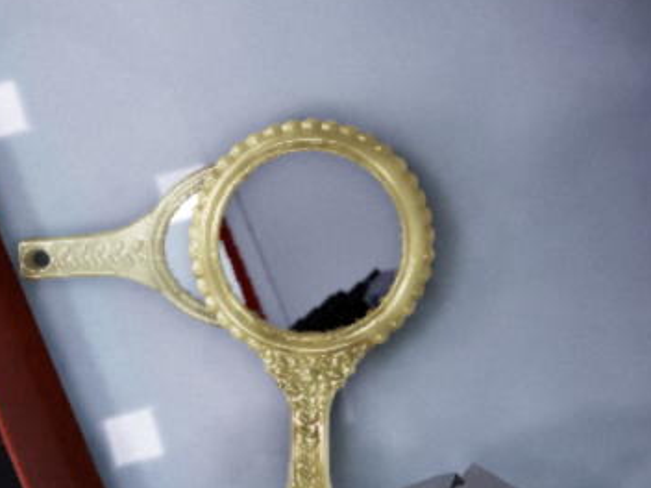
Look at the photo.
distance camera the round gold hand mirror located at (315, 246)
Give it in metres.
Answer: Close to 0.146 m.
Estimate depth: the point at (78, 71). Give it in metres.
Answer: That's 0.157 m.
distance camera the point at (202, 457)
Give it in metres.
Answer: About 0.174 m from the camera.
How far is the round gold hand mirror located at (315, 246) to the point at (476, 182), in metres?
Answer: Roughly 0.067 m.
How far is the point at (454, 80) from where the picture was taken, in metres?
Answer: 0.151 m from the camera.
